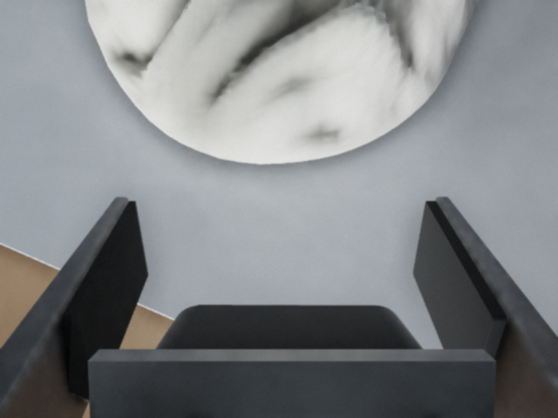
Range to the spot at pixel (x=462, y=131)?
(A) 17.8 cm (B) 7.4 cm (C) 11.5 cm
(A) 17.8 cm
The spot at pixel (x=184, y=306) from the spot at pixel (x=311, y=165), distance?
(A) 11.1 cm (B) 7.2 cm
(B) 7.2 cm
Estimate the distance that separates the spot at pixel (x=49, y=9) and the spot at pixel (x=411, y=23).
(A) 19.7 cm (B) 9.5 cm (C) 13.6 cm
(C) 13.6 cm
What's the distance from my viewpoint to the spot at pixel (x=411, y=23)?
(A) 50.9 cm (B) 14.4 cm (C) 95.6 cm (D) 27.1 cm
(B) 14.4 cm
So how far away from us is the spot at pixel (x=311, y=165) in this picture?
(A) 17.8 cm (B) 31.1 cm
(A) 17.8 cm
